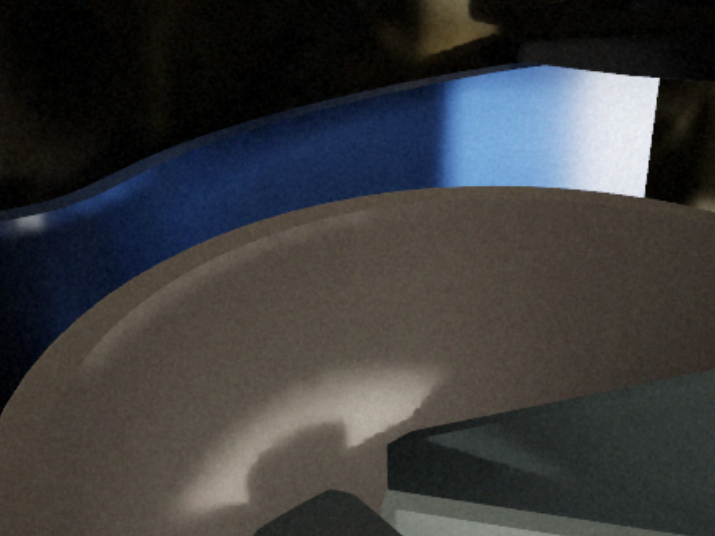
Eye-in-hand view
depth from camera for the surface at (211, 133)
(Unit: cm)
Roughly 12.6cm.
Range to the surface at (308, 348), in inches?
Roughly 4.4in.
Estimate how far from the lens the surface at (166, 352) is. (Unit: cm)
Roughly 9.6cm.
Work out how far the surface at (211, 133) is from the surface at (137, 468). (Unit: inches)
Roughly 1.9in.
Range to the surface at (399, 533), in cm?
Roughly 11.4cm.
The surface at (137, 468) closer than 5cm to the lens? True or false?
False.
